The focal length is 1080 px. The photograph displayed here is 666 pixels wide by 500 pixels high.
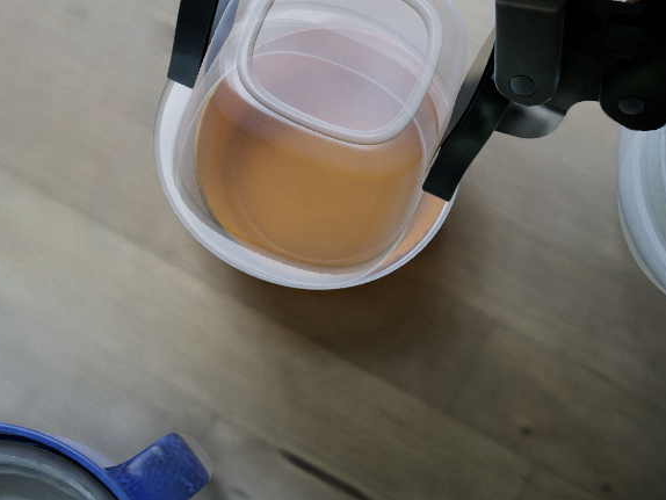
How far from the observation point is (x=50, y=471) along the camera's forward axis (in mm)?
300

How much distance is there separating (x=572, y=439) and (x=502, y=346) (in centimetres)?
3.5

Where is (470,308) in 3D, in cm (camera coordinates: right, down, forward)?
(4.3, 1.8, 33.6)

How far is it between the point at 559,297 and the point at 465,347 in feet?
0.109

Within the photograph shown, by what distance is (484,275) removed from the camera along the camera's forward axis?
338 millimetres

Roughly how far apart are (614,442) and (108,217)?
0.562ft

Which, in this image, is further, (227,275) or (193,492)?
(227,275)

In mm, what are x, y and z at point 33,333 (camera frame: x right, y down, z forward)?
(-93, 26, 334)

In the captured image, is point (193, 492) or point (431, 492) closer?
point (193, 492)

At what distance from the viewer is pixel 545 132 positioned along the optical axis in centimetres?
21.2

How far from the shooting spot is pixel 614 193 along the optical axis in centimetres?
34.1

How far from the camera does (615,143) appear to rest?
34.4cm

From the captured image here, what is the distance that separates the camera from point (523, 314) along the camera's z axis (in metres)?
0.336

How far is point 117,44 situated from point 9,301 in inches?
3.48

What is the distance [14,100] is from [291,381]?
4.94 inches

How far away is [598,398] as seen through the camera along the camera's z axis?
0.333 metres

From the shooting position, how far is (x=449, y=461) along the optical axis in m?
0.330

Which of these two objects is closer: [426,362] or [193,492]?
[193,492]

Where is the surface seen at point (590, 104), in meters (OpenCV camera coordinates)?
(0.082, -0.046, 0.345)

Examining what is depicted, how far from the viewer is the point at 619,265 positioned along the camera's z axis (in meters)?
0.338

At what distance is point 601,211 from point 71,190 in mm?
167
